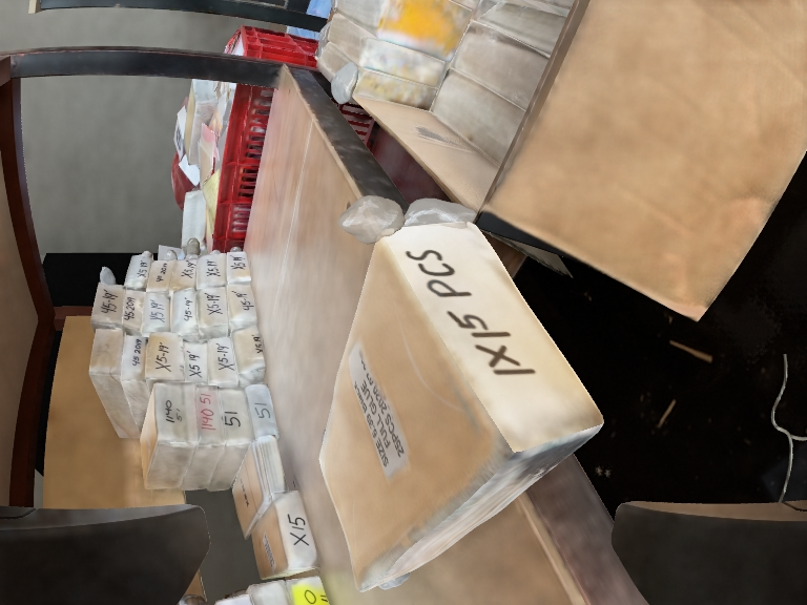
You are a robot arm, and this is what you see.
Q1. Should the hand be moved left or right to match up with pixel (x=502, y=154)?
A1. right

Q2. How far do the arm's fingertips sit from pixel (x=346, y=454)?
A2. ~124 millimeters

Q3. Find the gripper displacement, left-right and up-down in the camera view, that aligns it with pixel (x=453, y=95).
A3. right 48 millimeters, then up 249 millimeters

